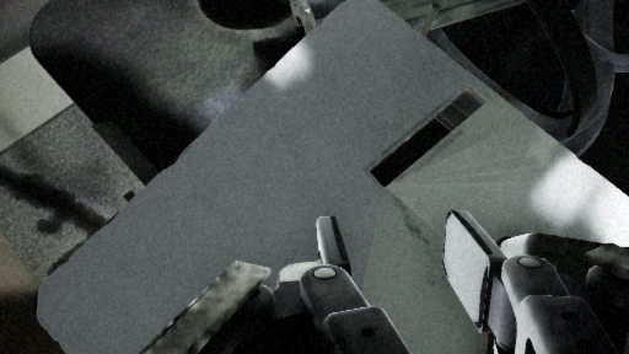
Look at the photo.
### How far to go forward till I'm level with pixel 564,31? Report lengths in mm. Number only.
81

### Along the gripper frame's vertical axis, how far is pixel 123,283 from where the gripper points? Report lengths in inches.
down: 1.3

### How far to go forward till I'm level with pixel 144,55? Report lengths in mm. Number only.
175

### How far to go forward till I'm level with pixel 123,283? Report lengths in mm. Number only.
29

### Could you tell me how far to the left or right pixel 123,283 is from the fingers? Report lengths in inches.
left: 4.0

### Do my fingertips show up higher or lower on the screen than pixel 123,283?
Higher

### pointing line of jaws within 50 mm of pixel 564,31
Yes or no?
No

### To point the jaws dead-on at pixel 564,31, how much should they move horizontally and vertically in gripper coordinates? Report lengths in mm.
right: 88, up: 61

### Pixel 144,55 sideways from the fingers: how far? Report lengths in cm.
left: 12.6

